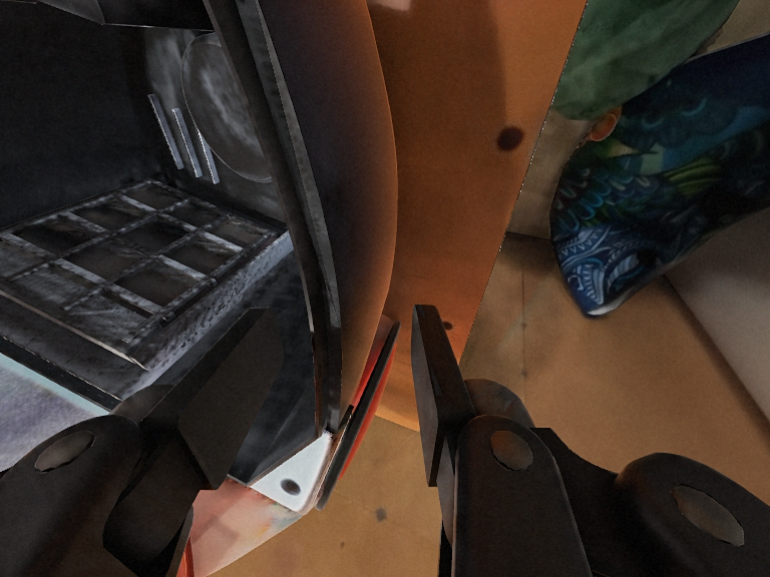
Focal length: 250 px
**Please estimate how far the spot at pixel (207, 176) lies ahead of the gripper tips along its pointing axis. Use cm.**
13.1 cm

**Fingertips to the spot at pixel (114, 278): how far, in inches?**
5.0 in

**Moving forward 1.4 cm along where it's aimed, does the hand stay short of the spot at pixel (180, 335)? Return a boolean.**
true

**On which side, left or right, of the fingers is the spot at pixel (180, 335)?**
left

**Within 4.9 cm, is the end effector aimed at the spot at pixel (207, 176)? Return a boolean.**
false

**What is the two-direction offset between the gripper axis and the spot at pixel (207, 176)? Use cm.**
11.6 cm left, then 3.9 cm up

